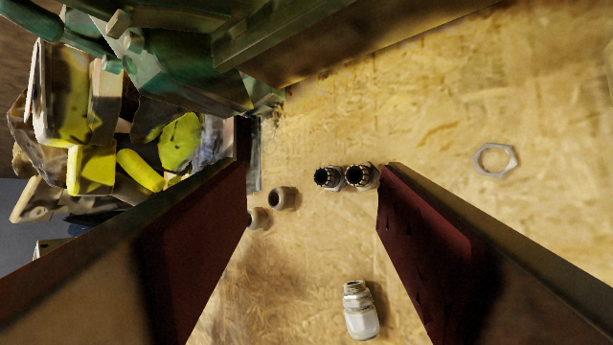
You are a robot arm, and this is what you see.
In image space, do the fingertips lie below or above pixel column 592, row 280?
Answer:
above
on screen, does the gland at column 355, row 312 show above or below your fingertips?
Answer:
below
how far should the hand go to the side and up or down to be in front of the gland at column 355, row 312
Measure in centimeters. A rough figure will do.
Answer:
right: 4 cm and down: 15 cm
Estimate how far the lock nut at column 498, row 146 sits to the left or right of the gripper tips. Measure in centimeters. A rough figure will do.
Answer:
right: 14 cm
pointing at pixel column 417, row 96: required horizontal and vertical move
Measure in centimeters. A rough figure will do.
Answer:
right: 10 cm and up: 3 cm
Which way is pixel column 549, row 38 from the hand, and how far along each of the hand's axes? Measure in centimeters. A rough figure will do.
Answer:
right: 17 cm, up: 7 cm and forward: 13 cm
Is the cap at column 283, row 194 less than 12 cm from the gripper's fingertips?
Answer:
no
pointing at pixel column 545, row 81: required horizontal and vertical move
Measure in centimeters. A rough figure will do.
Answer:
right: 17 cm and up: 4 cm
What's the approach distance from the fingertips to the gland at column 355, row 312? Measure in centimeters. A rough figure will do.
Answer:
~11 cm
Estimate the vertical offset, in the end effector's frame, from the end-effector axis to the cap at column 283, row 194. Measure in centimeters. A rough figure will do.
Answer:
down: 8 cm
